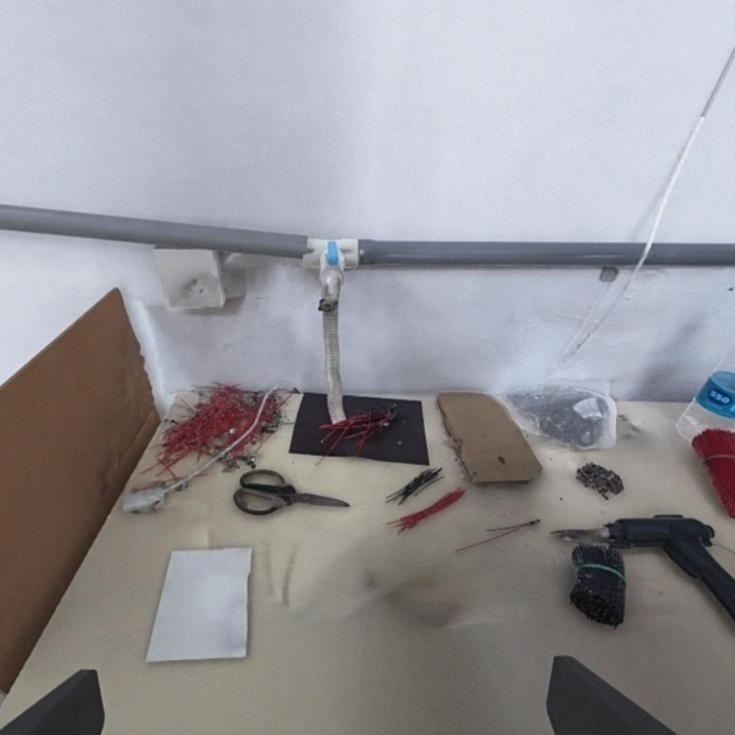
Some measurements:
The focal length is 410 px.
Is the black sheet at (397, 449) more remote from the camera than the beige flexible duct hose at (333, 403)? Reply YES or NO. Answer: YES.
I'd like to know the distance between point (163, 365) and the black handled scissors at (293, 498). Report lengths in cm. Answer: approx 33.2 cm
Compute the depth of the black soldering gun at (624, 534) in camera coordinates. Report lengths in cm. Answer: I'd say 51.0 cm.
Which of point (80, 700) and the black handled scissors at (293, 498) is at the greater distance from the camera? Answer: Farther: the black handled scissors at (293, 498)
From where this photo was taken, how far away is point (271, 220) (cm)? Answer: Roughly 54.5 cm from the viewpoint.
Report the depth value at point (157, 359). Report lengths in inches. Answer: Somewhere near 25.5 in.
